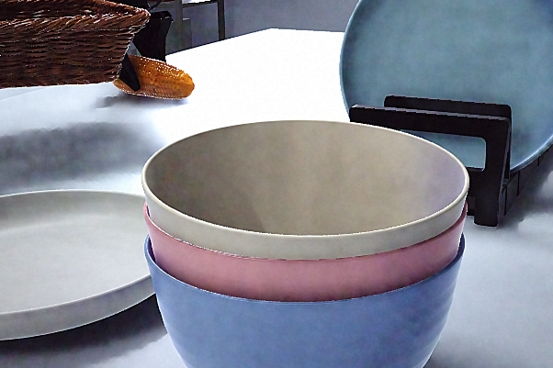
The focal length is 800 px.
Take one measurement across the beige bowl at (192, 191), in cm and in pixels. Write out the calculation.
Real size ≈ 14.2 cm
Opposite edges: (143, 189), (468, 189)
Size in pixels = 468 - 143 = 325 px
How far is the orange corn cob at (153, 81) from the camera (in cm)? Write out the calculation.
Real size ≈ 4.6 cm
Opposite edges: (150, 97), (159, 60)
Size in pixels = sqrt((159 - 150)^2 + (97 - 60)^2) = 38 px
Distance from the camera = focal length * real size / size in pixels = 800 * 4.6 / 38 = 96.8 cm
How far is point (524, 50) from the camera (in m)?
0.625
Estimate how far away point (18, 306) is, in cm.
44.4
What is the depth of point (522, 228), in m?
0.564
